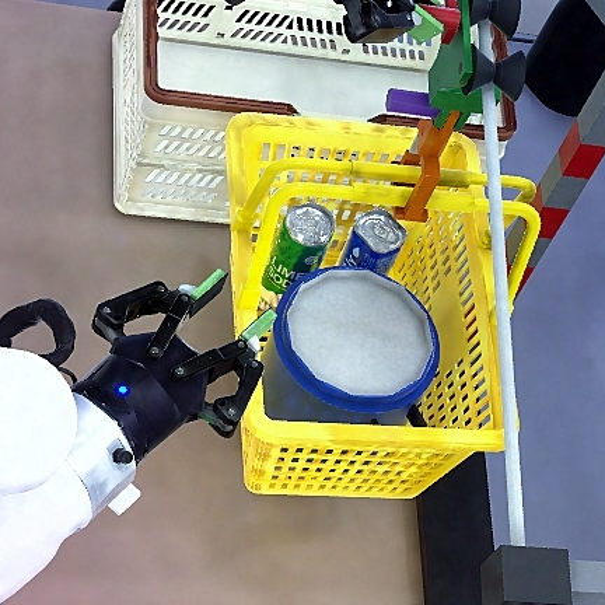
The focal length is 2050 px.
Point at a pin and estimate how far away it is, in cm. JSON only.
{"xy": [395, 101], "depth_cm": 168.3}
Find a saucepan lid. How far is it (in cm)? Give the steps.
Pixel: (370, 360)
Endpoints: (278, 301), (433, 378)
Size in pixels = sqrt((433 - 278)**2 + (378 - 301)**2) = 173 px
Real size ~ 16.2 cm
Distance from the camera = focal length * real size / size in pixels = 2050 * 16.2 / 173 = 192.0 cm
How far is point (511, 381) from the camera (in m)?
1.497
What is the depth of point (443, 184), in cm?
181.1
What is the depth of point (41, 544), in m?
1.390
